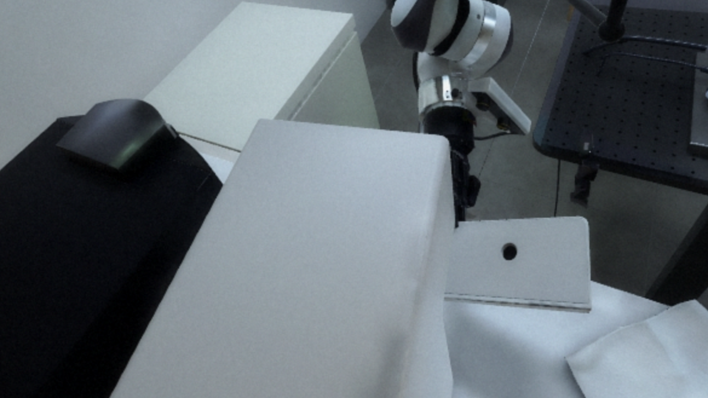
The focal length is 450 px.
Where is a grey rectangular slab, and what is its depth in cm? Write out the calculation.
Position in the image: (512, 254)
Endpoints: (517, 219), (517, 306)
Span in pixels = 306 - 219 = 87 px
Actual span ≈ 10.0 cm
Depth = focal length * actual span / span in pixels = 450 * 10.0 / 87 = 51.7 cm
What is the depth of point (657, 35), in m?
1.019
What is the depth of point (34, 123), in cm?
111.2
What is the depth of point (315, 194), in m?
0.340
